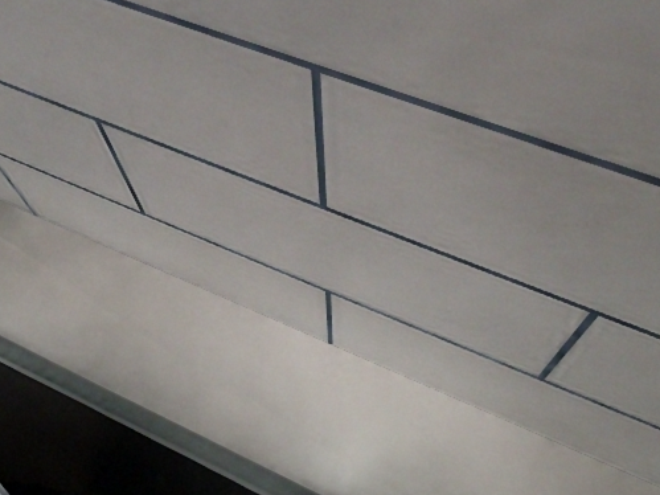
1. Work out how far point (262,74) is from the camera's viewpoint.
103 millimetres.
2. Checking: how far is point (400,50) from my camera right now?
87 millimetres.
3. Looking from the camera, how much further away is point (569,217) than point (611,101)?
21 millimetres.
4. hey which is further back, point (495,95) or point (550,271)
Point (550,271).
5. Give the depth of point (315,97) relative to the camera.
102 millimetres.
6. I need the actual distance from point (315,97) to point (569,217), not the on-screen one.
40 millimetres.
7. need distance point (550,271) to point (262,74)
55 millimetres.
